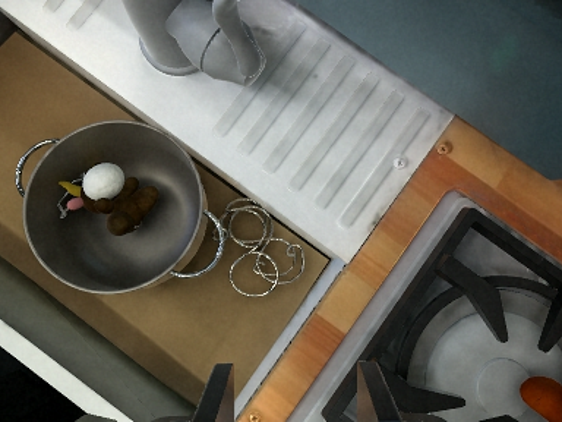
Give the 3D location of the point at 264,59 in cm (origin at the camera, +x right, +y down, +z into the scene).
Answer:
(-0.8, -7.5, 22.7)

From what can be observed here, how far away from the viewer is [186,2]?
0.222 meters

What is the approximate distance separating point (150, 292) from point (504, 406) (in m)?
0.250

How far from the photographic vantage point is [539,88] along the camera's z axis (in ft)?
0.513

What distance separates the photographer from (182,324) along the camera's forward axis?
0.350 meters

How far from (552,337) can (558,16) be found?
6.66 inches

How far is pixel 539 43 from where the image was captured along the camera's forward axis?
0.444 feet

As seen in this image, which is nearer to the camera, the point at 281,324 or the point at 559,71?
the point at 559,71

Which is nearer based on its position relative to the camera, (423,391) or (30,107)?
(423,391)

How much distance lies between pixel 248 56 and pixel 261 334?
0.215 metres

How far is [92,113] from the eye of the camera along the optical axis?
15.08 inches

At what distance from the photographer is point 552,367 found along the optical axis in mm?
239

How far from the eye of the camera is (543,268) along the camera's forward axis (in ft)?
0.787

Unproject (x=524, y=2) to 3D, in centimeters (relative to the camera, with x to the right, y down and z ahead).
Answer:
(6.6, -5.7, 12.4)

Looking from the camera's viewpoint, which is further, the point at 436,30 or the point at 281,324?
the point at 281,324

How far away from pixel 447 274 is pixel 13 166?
33.6 cm

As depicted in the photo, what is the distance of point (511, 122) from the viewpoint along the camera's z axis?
0.192 metres
